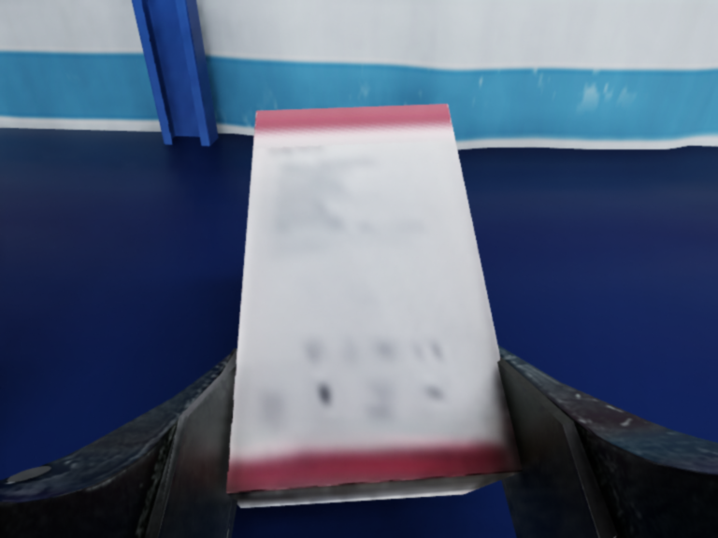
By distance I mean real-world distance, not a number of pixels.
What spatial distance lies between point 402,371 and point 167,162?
368 mm

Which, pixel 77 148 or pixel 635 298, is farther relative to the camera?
pixel 77 148

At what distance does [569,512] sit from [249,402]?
0.07m

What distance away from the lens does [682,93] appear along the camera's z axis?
0.43 meters

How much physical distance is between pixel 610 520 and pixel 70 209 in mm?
376

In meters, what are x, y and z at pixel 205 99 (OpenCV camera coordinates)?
(-0.141, -0.155, 0.436)

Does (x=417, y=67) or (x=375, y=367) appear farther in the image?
(x=417, y=67)

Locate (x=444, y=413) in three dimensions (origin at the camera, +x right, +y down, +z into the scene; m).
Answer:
(0.021, 0.036, 0.119)

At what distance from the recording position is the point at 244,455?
11.4 centimetres

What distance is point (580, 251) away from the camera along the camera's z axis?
305mm

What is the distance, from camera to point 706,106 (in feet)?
1.47

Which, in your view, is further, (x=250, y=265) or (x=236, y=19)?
(x=236, y=19)

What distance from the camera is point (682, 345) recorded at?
23.5 cm

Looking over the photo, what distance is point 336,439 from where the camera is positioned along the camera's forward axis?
116mm

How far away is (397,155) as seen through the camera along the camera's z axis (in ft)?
0.52

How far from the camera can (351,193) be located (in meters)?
0.15
